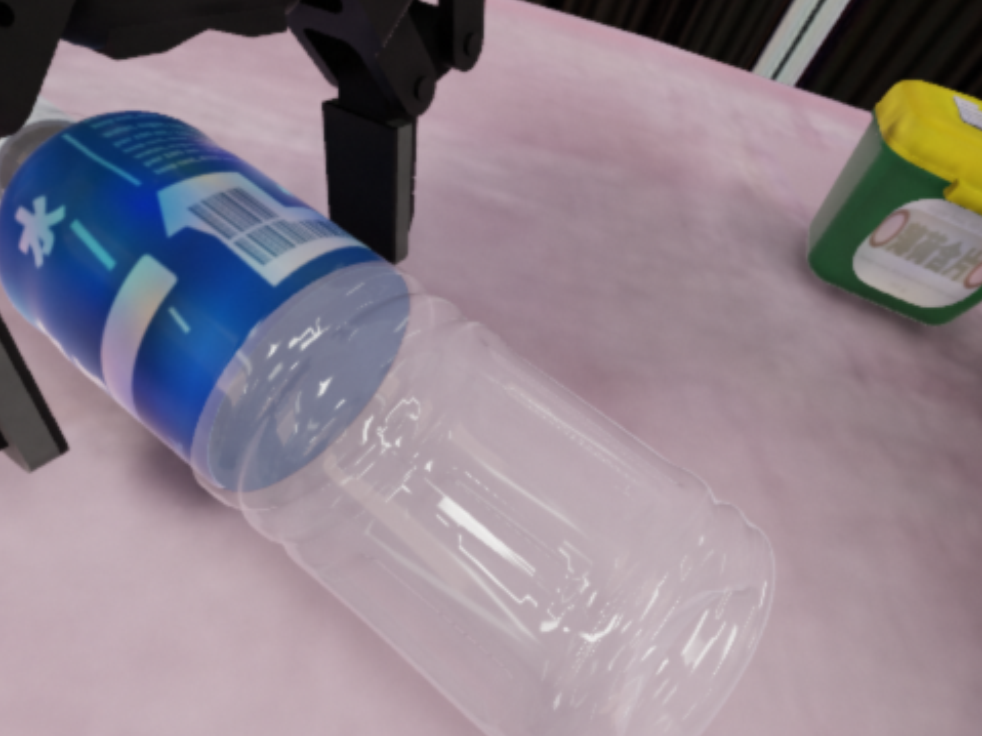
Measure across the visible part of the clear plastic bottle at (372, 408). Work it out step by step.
Physical size: about 5.9 cm
Edges: (265, 536), (458, 307)
Apparent size = sqrt((458 - 265)^2 + (536 - 307)^2) = 299 px
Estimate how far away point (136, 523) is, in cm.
14.2
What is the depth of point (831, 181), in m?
0.379
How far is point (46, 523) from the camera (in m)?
0.136
